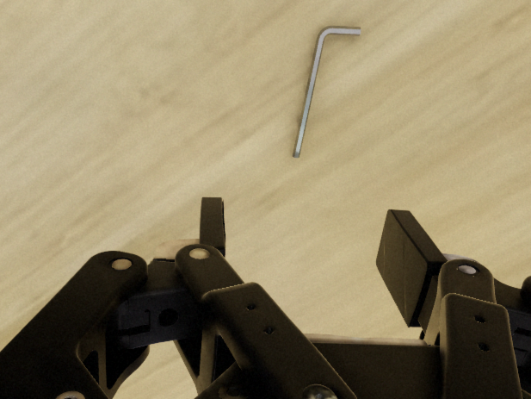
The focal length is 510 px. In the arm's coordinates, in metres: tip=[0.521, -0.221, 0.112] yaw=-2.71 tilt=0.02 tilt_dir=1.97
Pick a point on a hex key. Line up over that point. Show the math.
Hex key: at (345, 31)
Going straight down, the gripper lands at: (280, 154)
Offset right in the picture ≈ 0.019 m
Offset up in the picture ≈ 0.054 m
Picture right, in the arm's axes = (cos(yaw), sin(yaw)) = (cos(-2.71), sin(-2.71)) = (-0.908, -0.418)
Picture up, in the arm's axes = (-sin(yaw), cos(yaw)) = (0.418, -0.908)
Move = offset right · picture right + offset up · picture up = 0.019 · (-0.908, -0.418) + 0.054 · (0.418, -0.908) = (0.005, -0.057) m
New position = tip + move = (0.521, -0.221) + (0.005, -0.057) = (0.526, -0.278) m
Length of the move = √(0.005² + (-0.057)²) = 0.057 m
Lined up to begin with (within 0.02 m)? 0.057 ≥ 0.02, so no
